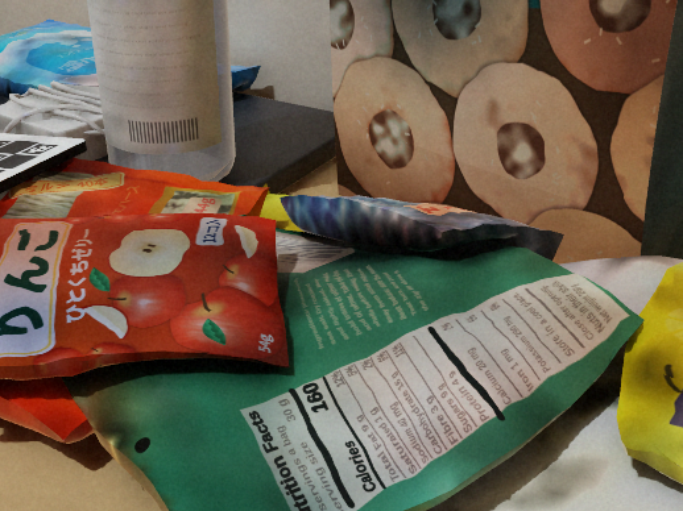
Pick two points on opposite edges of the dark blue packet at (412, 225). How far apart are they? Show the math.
Real span ≈ 13.2 cm
Endpoints: (285, 209), (560, 244)
Span in the image = √((560 − 285)² + (244 − 209)²) = 277 px
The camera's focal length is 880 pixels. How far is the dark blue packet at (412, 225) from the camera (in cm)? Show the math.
Distance = focal length × real span / span in the image = 880 × 13.2 / 277 = 41.9 cm
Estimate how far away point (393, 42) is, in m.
0.47
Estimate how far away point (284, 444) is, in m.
0.31
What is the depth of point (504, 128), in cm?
43.6
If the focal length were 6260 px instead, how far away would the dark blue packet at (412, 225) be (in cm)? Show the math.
Distance = focal length × real span / span in the image = 6260 × 13.2 / 277 = 298.3 cm
